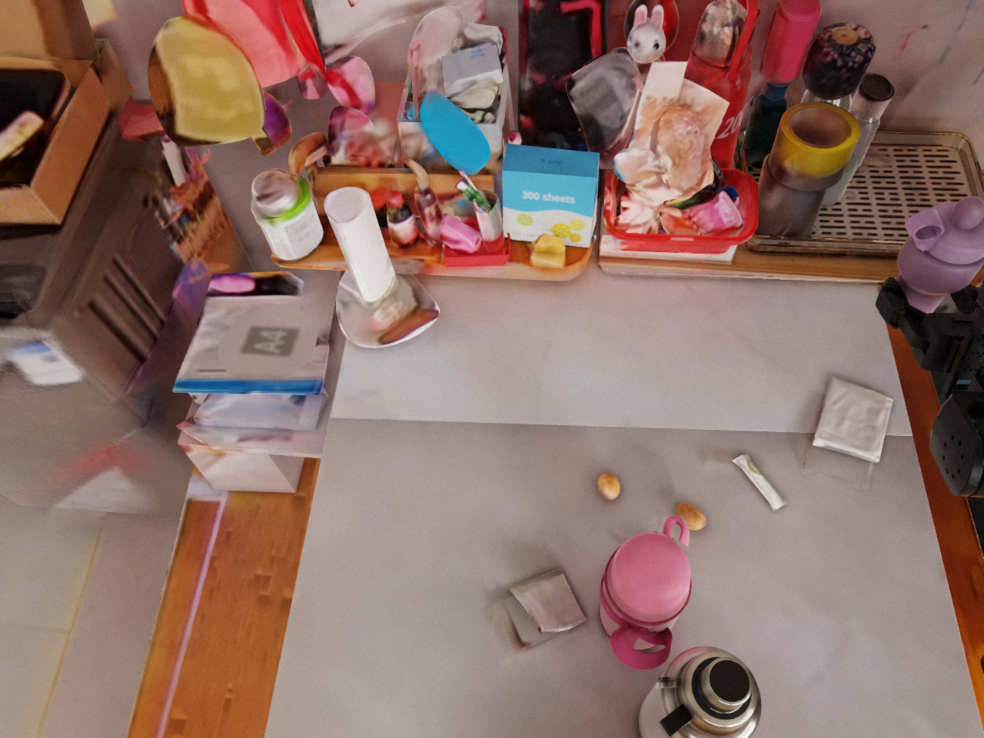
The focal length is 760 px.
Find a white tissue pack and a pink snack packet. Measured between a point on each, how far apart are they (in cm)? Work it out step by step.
White tissue pack: at (851, 423), depth ≈ 101.8 cm
Pink snack packet: at (725, 214), depth ≈ 104.5 cm
Difference across the image ≈ 32.7 cm
Depth difference = 104.5 − 101.8 = 2.7 cm
Straight-line distance = √(difference across the image² + depth difference²) = √(32.7² + 2.7²) = 32.8 cm
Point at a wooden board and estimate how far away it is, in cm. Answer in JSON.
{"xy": [801, 264], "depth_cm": 116.4}
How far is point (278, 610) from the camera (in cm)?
125.2
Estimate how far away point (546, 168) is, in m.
1.062
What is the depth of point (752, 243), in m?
1.173
